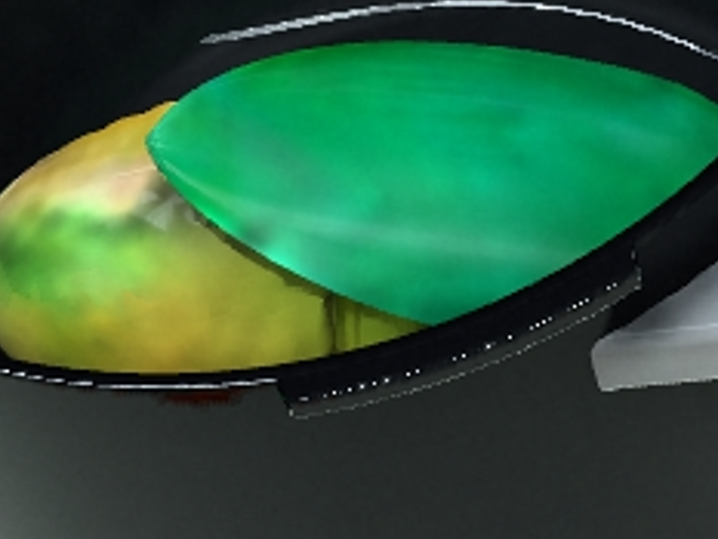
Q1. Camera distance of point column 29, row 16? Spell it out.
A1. four hundred thirty-five millimetres

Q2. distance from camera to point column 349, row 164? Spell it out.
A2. three hundred eighty-seven millimetres

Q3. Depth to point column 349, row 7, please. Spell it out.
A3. four hundred fifty-one millimetres

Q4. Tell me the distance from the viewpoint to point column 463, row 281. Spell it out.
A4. three hundred eighty-four millimetres

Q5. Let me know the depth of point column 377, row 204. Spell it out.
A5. three hundred eighty-five millimetres

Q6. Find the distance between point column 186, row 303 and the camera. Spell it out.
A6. three hundred ninety-two millimetres

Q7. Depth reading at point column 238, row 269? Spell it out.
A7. three hundred ninety millimetres

